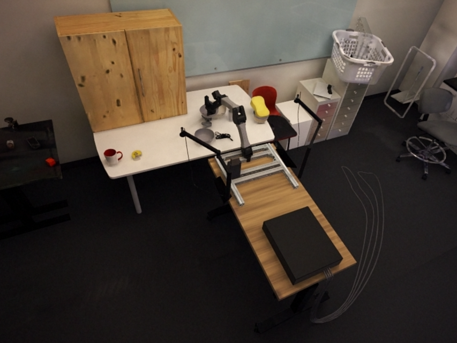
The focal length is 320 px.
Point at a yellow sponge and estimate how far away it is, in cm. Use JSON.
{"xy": [259, 110], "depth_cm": 292.0}
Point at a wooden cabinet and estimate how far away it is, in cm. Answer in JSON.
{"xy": [103, 57], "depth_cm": 223.0}
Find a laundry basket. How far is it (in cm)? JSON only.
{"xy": [351, 67], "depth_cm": 322.0}
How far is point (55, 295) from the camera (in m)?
2.421
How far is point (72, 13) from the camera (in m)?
2.302
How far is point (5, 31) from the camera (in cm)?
219.2
